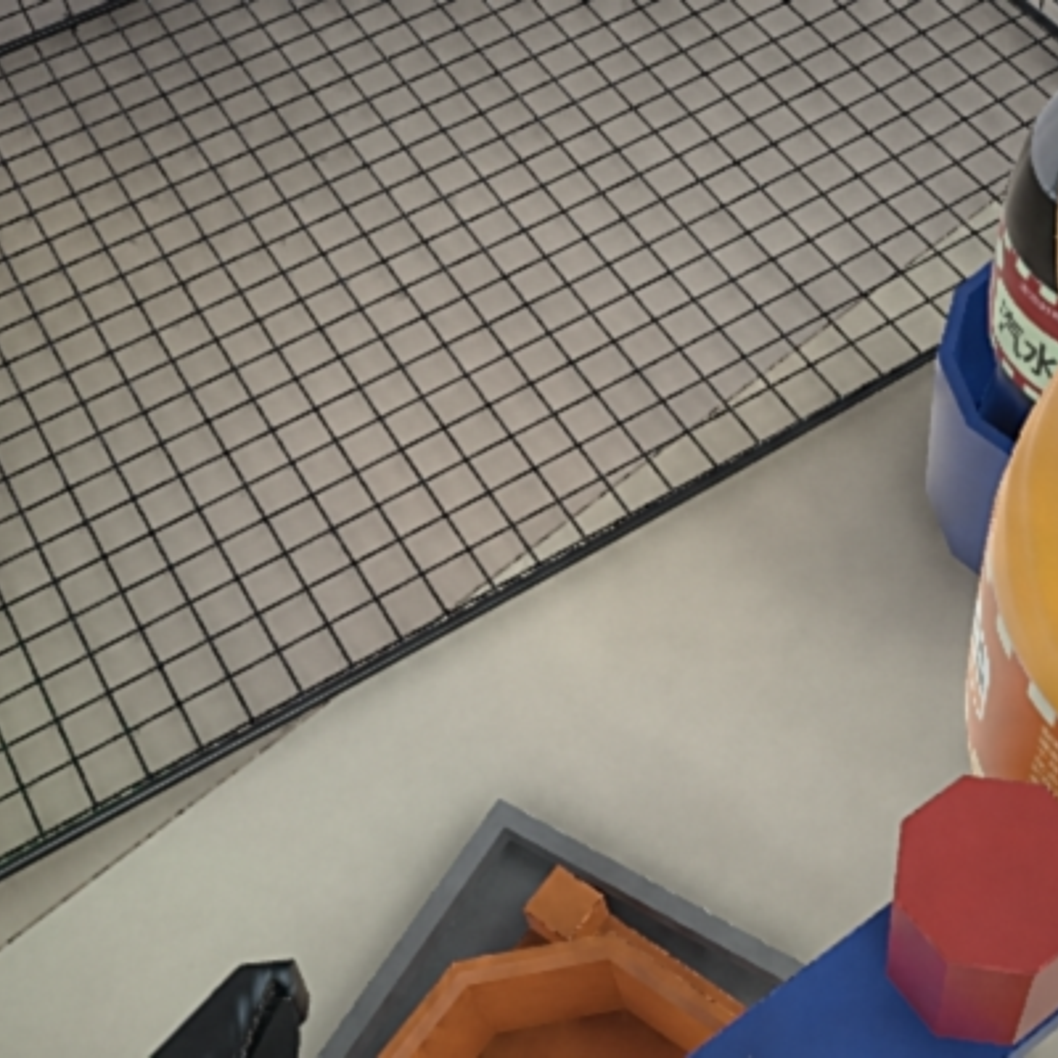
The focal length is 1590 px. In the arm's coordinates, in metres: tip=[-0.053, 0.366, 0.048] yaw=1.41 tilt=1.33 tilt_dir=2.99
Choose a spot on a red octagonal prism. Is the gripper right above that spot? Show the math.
Red octagonal prism: at (1009, 863)
Going straight down, the gripper lands: below the image
Offset right in the image ≈ 0.011 m
Offset up in the image ≈ 0.016 m
Image right, in the arm's axes = (cos(yaw), sin(yaw)) = (cos(1.41), sin(1.41)) = (0.160, 0.987)
Image up, in the arm's axes = (-sin(yaw), cos(yaw)) = (-0.987, 0.160)
Move = offset right × image right + offset up × image up = 0.011 × (0.160, 0.987) + 0.016 × (-0.987, 0.160) = (-0.014, 0.013) m
Target = tip + move = (-0.053, 0.366) + (-0.014, 0.013) = (-0.067, 0.379) m
Length of the move = √((-0.014)² + 0.013²) = 0.019 m
Lined up (within 0.02 m)? 0.019 < 0.02, so yes
